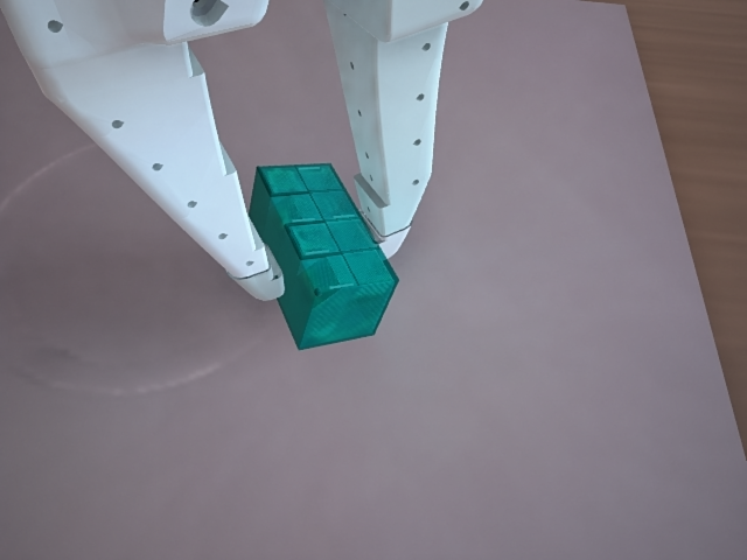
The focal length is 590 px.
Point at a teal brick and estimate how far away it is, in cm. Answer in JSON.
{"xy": [340, 272], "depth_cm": 12.4}
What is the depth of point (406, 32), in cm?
8.9
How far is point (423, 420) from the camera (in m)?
0.136
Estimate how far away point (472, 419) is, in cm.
13.6
